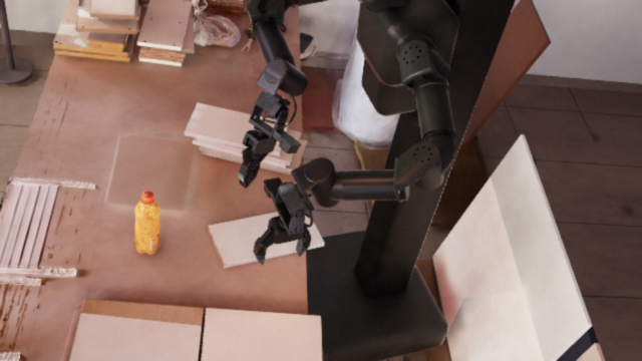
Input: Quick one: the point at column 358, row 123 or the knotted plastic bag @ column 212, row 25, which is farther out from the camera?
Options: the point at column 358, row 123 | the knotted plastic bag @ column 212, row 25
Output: the point at column 358, row 123
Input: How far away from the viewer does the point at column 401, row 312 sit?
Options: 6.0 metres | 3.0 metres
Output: 3.0 metres
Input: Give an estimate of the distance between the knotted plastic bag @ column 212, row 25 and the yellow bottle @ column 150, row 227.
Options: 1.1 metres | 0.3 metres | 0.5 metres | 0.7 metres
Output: 1.1 metres
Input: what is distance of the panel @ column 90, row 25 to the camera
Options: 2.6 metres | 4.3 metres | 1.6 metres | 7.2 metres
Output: 2.6 metres
